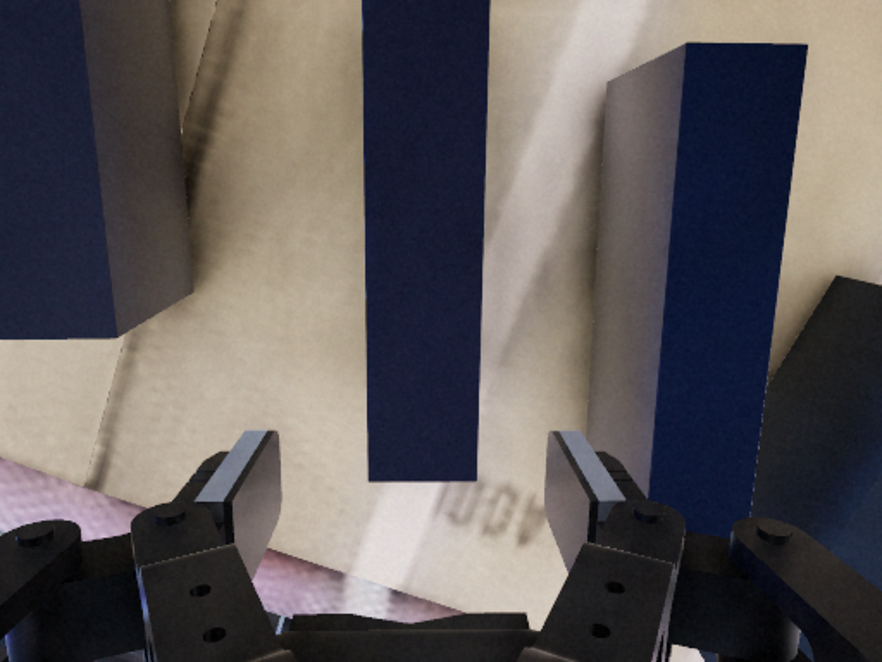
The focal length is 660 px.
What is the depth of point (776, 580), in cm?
9.4
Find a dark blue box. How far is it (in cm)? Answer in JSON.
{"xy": [416, 442], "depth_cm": 20.3}
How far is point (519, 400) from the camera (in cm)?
28.3
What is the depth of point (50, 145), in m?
0.178
